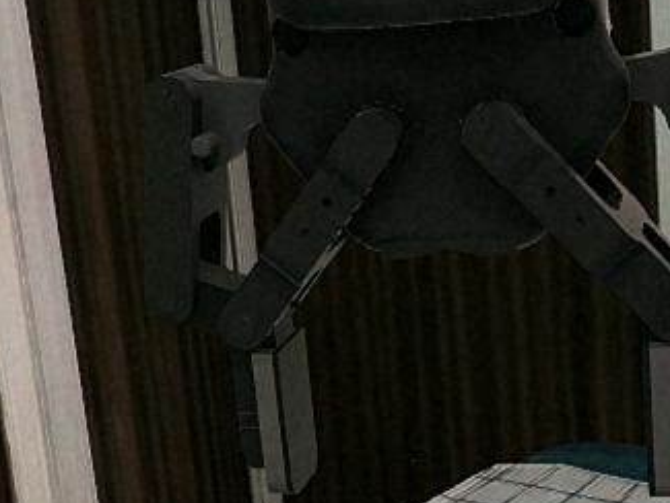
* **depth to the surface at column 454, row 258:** 143 centimeters
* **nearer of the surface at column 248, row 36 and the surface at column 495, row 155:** The surface at column 495, row 155
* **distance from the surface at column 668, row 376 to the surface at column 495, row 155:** 6 centimeters
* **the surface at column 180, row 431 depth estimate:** 117 centimeters
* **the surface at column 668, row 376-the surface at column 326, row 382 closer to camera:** The surface at column 668, row 376
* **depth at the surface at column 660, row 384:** 31 centimeters
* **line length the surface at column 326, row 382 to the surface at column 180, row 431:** 28 centimeters
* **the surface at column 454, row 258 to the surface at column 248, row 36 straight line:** 30 centimeters
